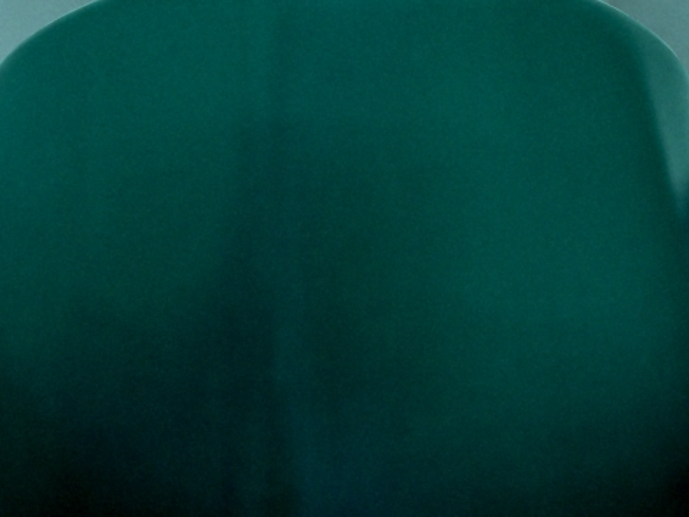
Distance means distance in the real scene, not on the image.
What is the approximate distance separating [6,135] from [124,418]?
2.5cm

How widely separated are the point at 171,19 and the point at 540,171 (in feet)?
0.08

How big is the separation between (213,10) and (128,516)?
30 mm

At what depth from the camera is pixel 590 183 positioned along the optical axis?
54mm

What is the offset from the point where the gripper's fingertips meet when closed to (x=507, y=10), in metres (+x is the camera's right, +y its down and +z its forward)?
(0.010, -0.011, -0.047)

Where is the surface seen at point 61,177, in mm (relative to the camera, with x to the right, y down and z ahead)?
(-18, -5, 56)

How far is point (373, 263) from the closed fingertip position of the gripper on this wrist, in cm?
5.4

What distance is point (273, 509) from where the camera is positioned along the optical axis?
0.142 feet

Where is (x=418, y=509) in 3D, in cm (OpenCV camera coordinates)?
(0.4, 1.3, 4.5)

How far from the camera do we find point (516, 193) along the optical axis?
52 millimetres

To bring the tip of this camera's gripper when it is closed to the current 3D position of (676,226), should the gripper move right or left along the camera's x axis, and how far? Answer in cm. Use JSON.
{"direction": "right", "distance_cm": 2.2}

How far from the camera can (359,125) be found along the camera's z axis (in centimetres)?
5.1

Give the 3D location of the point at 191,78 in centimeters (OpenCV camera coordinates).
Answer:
(-0.9, -1.1, 5.3)

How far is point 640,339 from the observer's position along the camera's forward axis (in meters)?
0.05

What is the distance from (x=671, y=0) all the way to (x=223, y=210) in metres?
0.08

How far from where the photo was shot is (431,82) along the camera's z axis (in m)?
0.05

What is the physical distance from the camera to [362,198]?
0.05m

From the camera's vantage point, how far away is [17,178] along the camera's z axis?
2.32 inches

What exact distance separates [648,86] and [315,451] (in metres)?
0.04

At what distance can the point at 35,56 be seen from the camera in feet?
0.20
